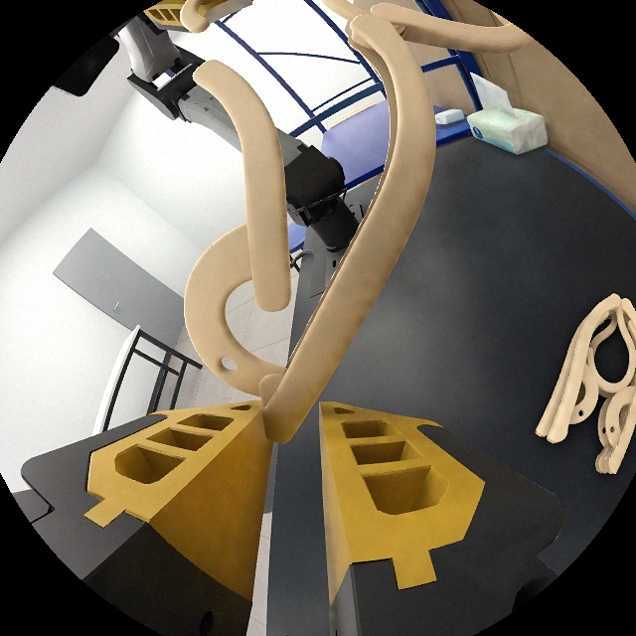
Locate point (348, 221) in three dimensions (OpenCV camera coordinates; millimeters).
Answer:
(43, -137, 324)

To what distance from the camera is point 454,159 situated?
323mm

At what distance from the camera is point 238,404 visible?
65 millimetres

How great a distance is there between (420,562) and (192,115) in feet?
1.34

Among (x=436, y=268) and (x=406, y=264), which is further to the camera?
(x=406, y=264)

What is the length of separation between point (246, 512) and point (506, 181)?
0.41 meters

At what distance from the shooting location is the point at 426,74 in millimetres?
432

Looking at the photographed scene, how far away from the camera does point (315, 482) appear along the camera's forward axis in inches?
7.67

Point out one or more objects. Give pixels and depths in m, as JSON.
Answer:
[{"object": "tissue pack", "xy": [503, 122], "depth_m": 0.217}, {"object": "beige folding hanger", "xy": [312, 360], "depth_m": 0.057}]

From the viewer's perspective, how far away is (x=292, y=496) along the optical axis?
0.648ft

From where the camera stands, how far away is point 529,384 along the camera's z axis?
0.429 feet

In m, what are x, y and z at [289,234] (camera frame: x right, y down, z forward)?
(-0.158, -0.468, 1.297)

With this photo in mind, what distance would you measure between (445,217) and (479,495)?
33.1cm

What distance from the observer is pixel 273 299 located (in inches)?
2.16

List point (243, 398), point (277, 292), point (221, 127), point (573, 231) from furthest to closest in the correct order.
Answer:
point (243, 398) > point (221, 127) > point (573, 231) > point (277, 292)

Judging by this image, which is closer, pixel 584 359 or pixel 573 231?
pixel 584 359

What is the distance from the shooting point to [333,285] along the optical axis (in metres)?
0.05

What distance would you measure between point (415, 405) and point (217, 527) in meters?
0.19
